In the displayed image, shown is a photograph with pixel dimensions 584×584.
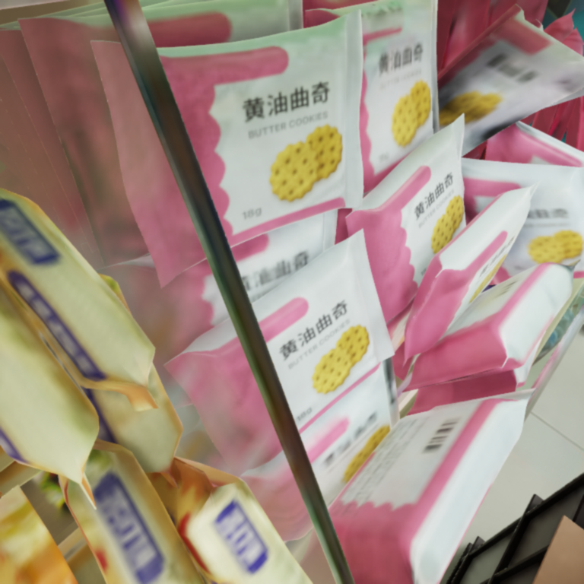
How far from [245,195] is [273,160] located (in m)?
0.012

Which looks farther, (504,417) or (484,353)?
(484,353)

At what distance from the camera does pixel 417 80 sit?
0.176 meters

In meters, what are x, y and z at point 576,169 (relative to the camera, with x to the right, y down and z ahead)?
(0.113, -0.049, 0.189)

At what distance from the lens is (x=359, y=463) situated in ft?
0.599

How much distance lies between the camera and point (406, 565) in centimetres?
11.1

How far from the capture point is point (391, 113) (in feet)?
0.568

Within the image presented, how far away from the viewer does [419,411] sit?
20.2 centimetres

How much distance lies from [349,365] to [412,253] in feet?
0.169

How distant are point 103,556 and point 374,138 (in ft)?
0.485

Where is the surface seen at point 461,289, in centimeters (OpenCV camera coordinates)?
(5.9, -0.1, 16.5)

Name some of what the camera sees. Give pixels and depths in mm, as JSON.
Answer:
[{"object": "butter cookie packet", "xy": [486, 349], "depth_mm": 165}]

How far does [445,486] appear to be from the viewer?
0.125 meters

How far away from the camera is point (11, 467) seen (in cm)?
18.0

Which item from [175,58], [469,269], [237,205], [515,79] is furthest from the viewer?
[515,79]

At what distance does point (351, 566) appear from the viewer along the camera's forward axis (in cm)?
13.0

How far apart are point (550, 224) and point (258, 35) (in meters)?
0.144

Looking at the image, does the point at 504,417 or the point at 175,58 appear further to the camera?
the point at 504,417
